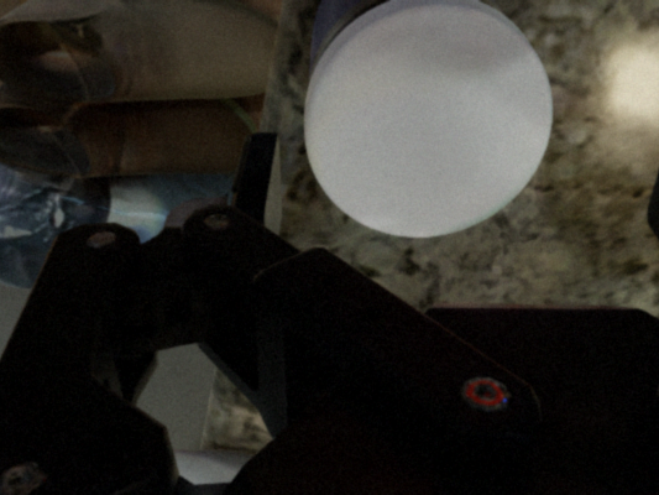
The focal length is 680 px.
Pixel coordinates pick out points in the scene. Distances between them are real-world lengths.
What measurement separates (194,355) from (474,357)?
753 millimetres

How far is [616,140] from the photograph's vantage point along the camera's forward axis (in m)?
0.27

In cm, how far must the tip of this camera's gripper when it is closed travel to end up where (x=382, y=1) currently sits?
4.5

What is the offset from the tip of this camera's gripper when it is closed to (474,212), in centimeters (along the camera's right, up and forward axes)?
(0.9, -1.4, 2.2)

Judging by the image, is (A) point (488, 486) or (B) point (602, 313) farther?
(B) point (602, 313)

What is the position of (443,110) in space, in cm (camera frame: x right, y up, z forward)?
(2.9, 3.5, 17.5)

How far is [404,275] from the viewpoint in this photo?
0.30 m

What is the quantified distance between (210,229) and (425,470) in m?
0.06

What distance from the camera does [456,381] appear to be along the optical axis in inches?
3.01

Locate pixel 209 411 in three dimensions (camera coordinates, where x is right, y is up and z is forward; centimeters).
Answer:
(-6.5, -8.9, 36.8)

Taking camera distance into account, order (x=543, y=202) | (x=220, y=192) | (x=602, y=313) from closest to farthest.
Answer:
(x=602, y=313)
(x=543, y=202)
(x=220, y=192)

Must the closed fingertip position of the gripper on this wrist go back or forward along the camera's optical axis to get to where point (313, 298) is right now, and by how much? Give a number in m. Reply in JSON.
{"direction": "back", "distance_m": 0.080}

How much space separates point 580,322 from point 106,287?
0.07 m

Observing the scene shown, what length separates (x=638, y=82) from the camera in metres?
0.26

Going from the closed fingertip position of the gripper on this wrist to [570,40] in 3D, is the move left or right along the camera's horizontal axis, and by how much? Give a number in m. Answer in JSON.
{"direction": "right", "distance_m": 0.056}

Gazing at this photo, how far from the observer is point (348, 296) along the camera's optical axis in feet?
0.29

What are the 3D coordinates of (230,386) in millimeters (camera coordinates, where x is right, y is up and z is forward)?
(-51, -71, 344)

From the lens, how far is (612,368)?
0.292 feet

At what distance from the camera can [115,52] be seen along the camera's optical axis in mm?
519

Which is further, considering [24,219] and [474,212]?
[24,219]

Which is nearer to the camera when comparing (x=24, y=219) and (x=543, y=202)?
(x=543, y=202)

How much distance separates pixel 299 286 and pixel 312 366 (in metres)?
0.02

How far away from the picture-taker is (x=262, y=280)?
9.5 cm

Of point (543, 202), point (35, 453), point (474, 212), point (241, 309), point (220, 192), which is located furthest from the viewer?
point (220, 192)

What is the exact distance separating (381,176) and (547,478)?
0.12 meters

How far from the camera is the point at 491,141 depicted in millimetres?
180

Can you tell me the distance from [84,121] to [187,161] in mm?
95
